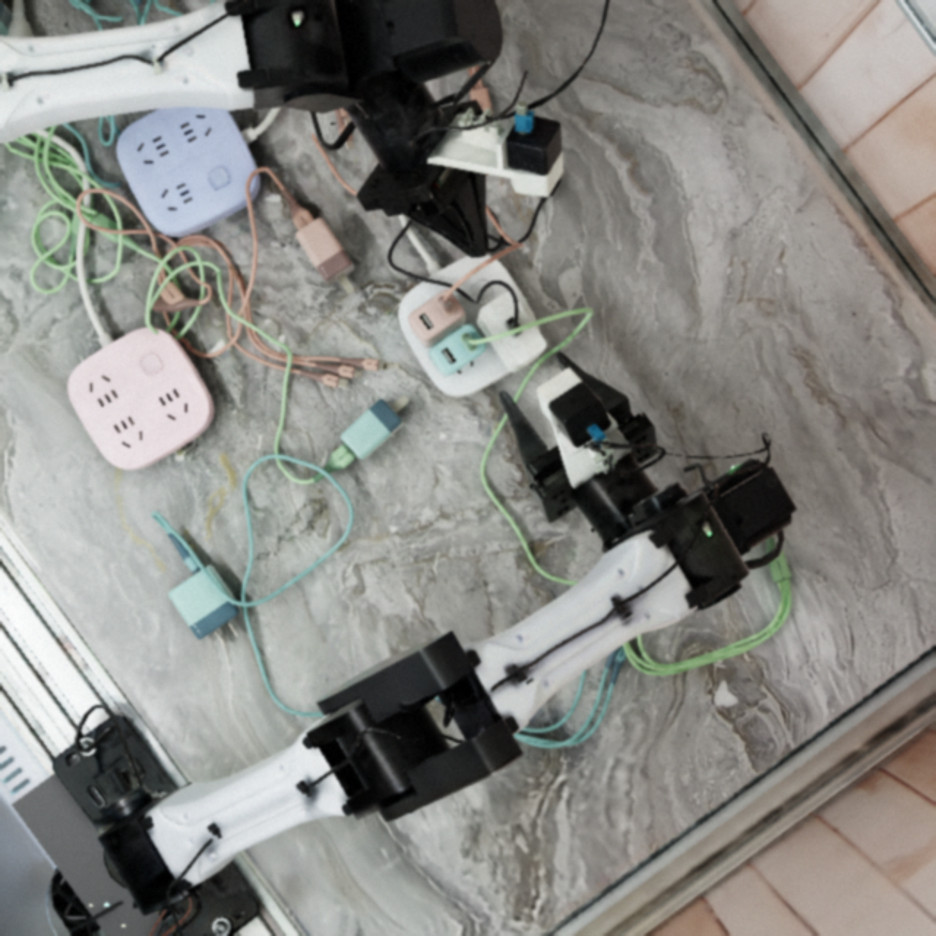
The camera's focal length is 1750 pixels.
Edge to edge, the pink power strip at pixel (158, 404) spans 0.3 feet.
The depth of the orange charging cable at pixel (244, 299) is 4.5 feet.
